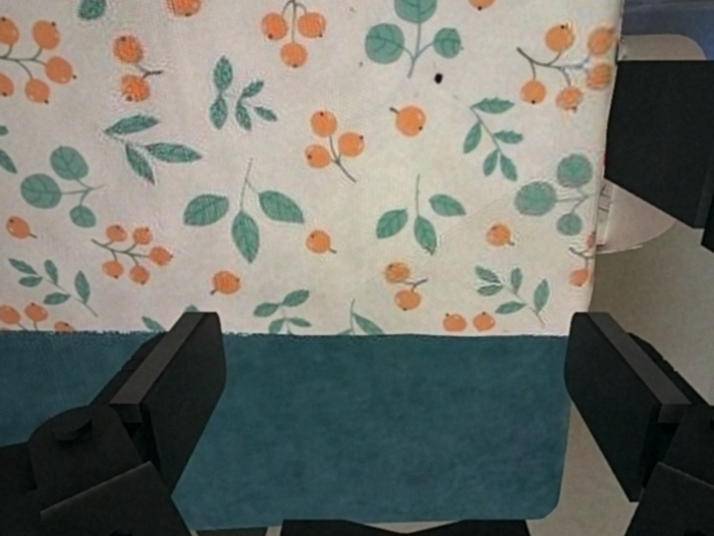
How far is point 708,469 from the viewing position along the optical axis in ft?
0.216

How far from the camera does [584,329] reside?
0.358 feet

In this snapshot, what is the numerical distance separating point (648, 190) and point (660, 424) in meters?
0.501

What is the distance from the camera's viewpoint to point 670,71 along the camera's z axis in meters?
0.455

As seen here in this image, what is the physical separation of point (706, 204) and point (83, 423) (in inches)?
19.21

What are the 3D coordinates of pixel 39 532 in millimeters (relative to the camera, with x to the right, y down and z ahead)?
(-47, 39, 77)

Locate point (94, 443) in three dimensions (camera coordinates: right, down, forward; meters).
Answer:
(-0.039, 0.026, 0.076)

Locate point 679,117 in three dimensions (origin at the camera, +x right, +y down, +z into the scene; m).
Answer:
(0.304, -0.141, 0.440)

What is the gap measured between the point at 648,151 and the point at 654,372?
0.502m

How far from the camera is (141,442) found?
8.7 cm

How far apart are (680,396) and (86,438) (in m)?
0.097

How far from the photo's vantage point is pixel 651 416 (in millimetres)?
82

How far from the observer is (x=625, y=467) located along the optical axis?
90 millimetres

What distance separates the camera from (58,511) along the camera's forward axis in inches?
2.30

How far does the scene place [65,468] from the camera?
71 millimetres

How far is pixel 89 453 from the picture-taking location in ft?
0.242

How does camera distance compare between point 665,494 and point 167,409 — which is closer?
point 665,494

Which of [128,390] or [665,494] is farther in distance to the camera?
[128,390]

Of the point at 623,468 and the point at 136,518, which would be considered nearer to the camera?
the point at 136,518

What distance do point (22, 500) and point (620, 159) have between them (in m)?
0.628

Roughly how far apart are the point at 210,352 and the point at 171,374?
0.81 inches
